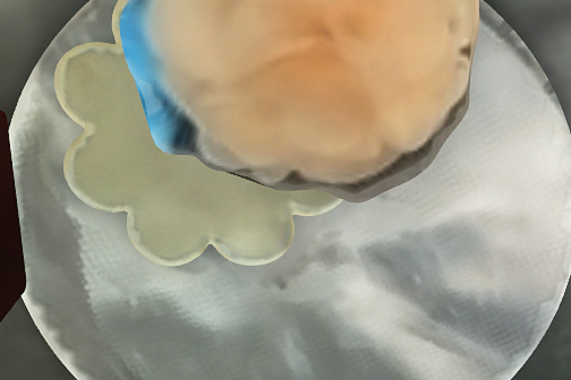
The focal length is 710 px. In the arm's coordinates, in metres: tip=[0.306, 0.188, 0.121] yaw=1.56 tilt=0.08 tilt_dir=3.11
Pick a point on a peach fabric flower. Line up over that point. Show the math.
Peach fabric flower: at (329, 8)
Spot straight below the gripper: (332, 139)
Offset right in the picture ≈ -0.001 m
Offset up in the picture ≈ 0.019 m
Picture right, in the arm's axes = (cos(yaw), sin(yaw)) = (cos(1.56), sin(1.56)) = (0.011, 1.000)
Picture up, in the arm's axes = (-sin(yaw), cos(yaw)) = (-1.000, 0.011)
Move = offset right × picture right + offset up × picture up = -0.001 × (0.011, 1.000) + 0.019 × (-1.000, 0.011) = (-0.019, -0.001) m
Goal = tip + move = (0.306, 0.188) + (-0.019, -0.001) = (0.287, 0.187) m
Length of the move = √((-0.019)² + (-0.001)²) = 0.019 m
Lined up before moving (within 0.02 m)? 0.019 < 0.02, so yes
